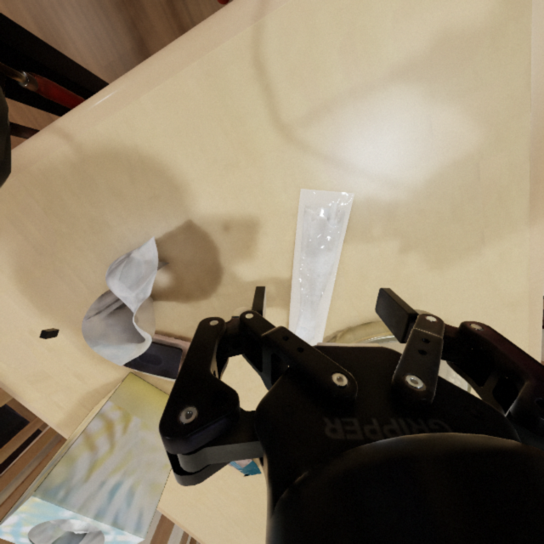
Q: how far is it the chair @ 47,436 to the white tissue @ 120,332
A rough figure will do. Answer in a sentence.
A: That's roughly 64 centimetres.
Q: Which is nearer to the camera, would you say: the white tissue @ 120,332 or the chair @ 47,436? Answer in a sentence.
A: The white tissue is closest.
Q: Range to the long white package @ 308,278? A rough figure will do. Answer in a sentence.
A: It's 22 centimetres away.
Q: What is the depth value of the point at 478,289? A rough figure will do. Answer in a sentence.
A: It's 24 centimetres away.
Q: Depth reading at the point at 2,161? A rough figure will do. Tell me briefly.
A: 7 centimetres or so.
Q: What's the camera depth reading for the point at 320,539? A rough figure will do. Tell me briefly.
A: 3 centimetres from the camera.
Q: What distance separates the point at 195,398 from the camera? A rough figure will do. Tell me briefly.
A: About 7 centimetres.
